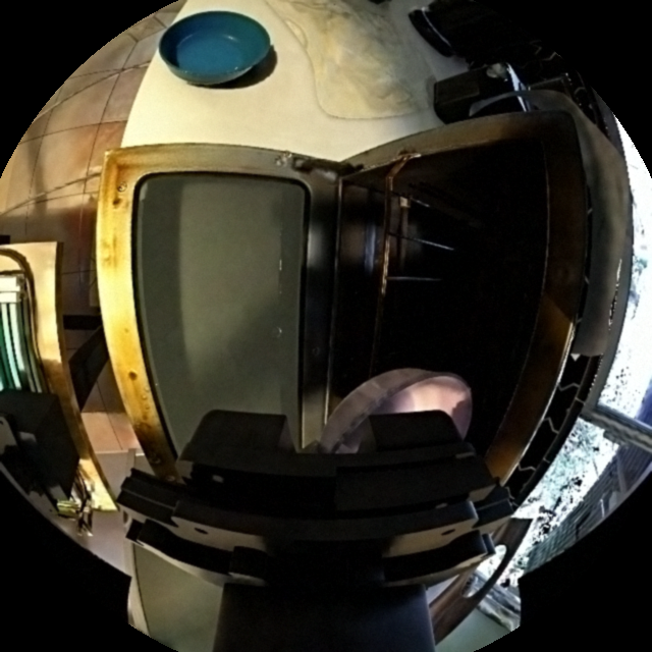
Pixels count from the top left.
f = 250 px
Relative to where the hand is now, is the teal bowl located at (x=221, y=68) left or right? left
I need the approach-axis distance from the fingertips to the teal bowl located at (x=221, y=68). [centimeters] around 13.4 cm
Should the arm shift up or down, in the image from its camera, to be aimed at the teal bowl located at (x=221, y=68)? up
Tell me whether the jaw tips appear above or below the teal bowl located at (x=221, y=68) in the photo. below
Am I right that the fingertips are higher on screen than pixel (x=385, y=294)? no
